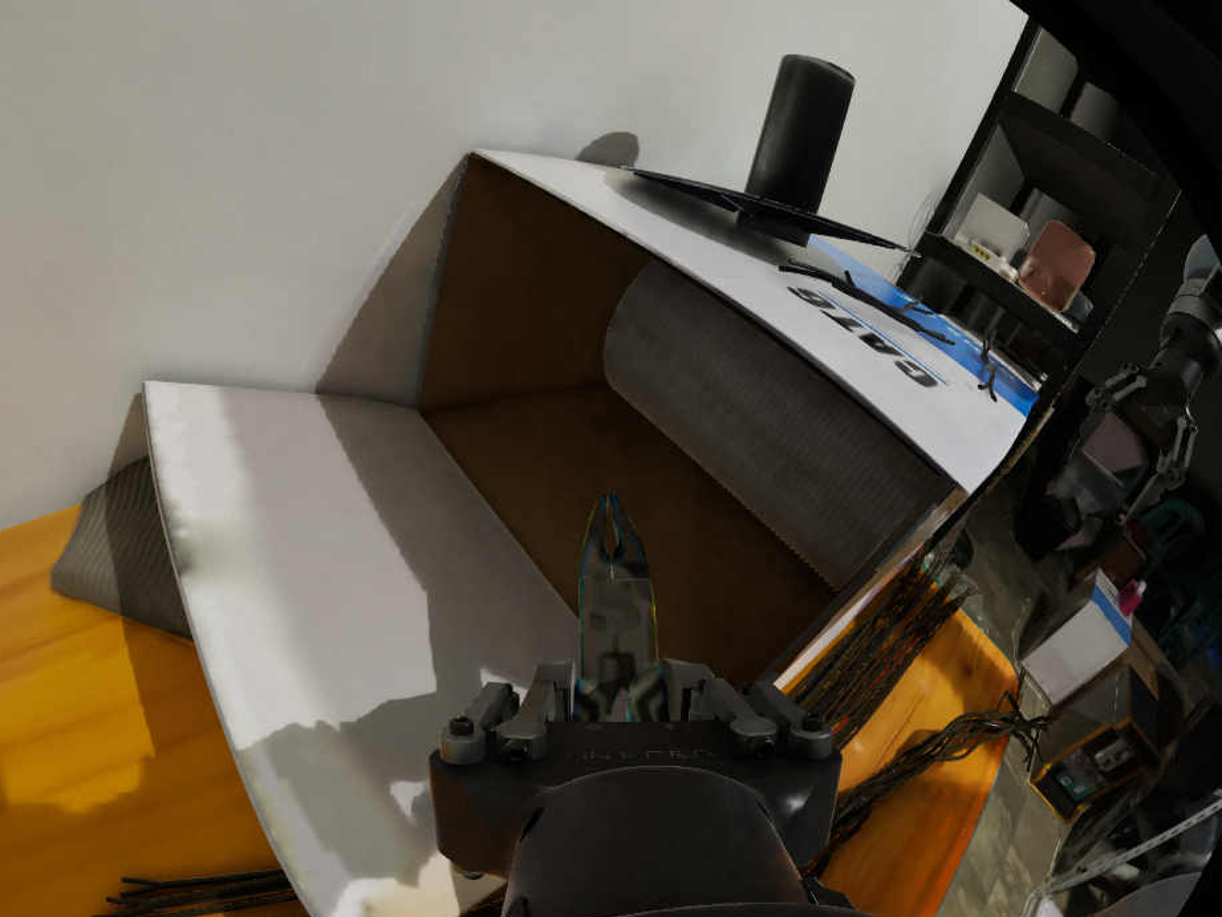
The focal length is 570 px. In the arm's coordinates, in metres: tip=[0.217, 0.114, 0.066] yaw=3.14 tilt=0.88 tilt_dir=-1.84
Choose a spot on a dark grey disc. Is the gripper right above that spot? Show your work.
Dark grey disc: at (783, 187)
Spot straight below the gripper: (566, 737)
Offset right in the image ~ 0.073 m
Offset up in the image ~ 0.278 m
Image right, in the arm's axes = (cos(yaw), sin(yaw)) = (cos(3.14), sin(3.14)) = (-1.000, 0.002)
Image up, in the arm's axes = (-sin(yaw), cos(yaw)) = (-0.002, -1.000)
Move = offset right * image right + offset up * image up = 0.073 * (-1.000, 0.002) + 0.278 * (-0.002, -1.000) = (-0.074, -0.278) m
New position = tip + move = (0.217, 0.114) + (-0.074, -0.278) = (0.143, -0.164) m
Length of the move = sqrt((-0.074)**2 + (-0.278)**2) = 0.288 m
Lined up (within 0.02 m)? 0.288 >= 0.02, so no
